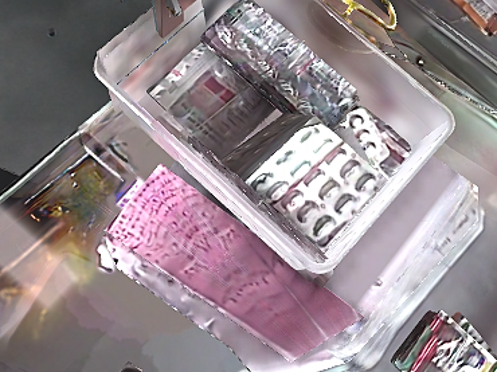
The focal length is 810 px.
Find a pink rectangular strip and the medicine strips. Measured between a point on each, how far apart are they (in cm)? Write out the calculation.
Pink rectangular strip: at (257, 274), depth ≈ 61.7 cm
Medicine strips: at (237, 105), depth ≈ 66.1 cm
Difference in the image plane ≈ 13.0 cm
Depth difference = 66.1 - 61.7 = 4.4 cm
Total distance = √(difference in the image plane² + depth difference²) = √(13.0² + 4.4²) = 13.7 cm
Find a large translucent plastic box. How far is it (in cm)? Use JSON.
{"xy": [426, 124], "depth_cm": 63.9}
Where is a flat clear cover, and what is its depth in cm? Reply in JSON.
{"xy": [438, 188], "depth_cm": 67.4}
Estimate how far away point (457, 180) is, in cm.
68.0
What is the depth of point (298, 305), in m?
0.614
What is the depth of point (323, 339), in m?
0.607
